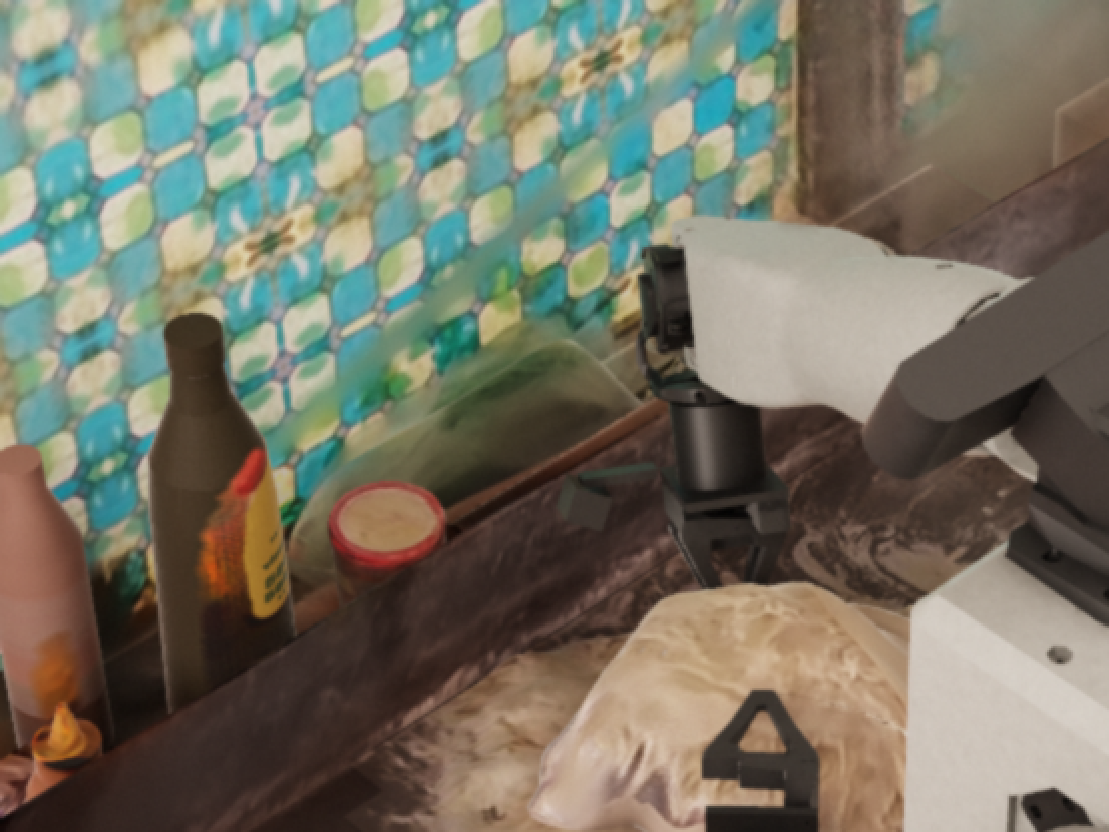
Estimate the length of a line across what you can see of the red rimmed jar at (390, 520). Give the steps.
Real size ≈ 7.4 cm
Edges: (333, 557), (432, 495)
Size in the image = √((432 − 333)² + (557 − 495)²) = 117 px
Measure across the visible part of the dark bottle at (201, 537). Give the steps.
Real size ≈ 7.7 cm
Edges: (152, 542), (282, 529)
Size in the image = √((282 − 152)² + (542 − 529)²) = 131 px
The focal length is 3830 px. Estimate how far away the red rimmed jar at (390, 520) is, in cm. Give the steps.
Depth = focal length × real size / size in the image = 3830 × 7.4 / 117 = 242.2 cm
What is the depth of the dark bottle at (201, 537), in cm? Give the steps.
Depth = focal length × real size / size in the image = 3830 × 7.7 / 131 = 225.1 cm
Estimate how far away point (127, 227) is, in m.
2.29
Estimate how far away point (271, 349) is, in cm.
243.7
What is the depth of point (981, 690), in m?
1.46
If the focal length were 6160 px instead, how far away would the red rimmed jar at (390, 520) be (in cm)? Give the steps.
Depth = focal length × real size / size in the image = 6160 × 7.4 / 117 = 389.6 cm
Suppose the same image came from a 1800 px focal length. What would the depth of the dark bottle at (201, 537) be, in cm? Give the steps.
Depth = focal length × real size / size in the image = 1800 × 7.7 / 131 = 105.8 cm
